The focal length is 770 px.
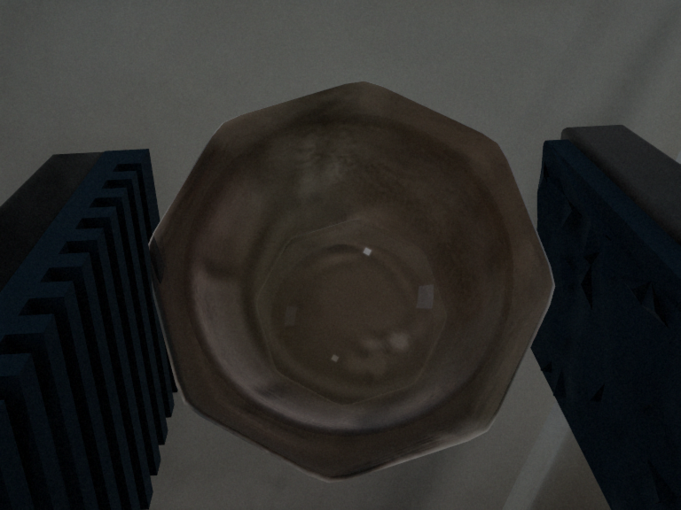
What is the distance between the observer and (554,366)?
70mm

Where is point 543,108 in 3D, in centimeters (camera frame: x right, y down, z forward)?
(4.2, -3.0, 16.0)

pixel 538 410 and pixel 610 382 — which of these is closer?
pixel 610 382

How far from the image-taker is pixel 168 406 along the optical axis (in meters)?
0.07

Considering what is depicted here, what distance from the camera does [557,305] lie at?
0.07 meters

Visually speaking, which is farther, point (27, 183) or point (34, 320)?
point (27, 183)

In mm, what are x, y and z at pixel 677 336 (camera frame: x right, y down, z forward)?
(20, 5, 46)

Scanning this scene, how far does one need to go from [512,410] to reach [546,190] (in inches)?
4.34

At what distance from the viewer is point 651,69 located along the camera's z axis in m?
0.17

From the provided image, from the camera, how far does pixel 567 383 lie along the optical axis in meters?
0.07

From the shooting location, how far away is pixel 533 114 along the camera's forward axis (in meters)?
0.16

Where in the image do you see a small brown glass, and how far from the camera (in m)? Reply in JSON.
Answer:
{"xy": [380, 210], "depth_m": 0.083}

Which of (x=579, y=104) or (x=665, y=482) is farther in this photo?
(x=579, y=104)

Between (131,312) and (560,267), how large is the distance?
0.04 meters

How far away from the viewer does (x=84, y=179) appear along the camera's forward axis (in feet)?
0.21

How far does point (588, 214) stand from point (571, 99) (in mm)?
109

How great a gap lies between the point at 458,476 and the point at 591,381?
0.10 metres

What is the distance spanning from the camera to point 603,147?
6.6 centimetres
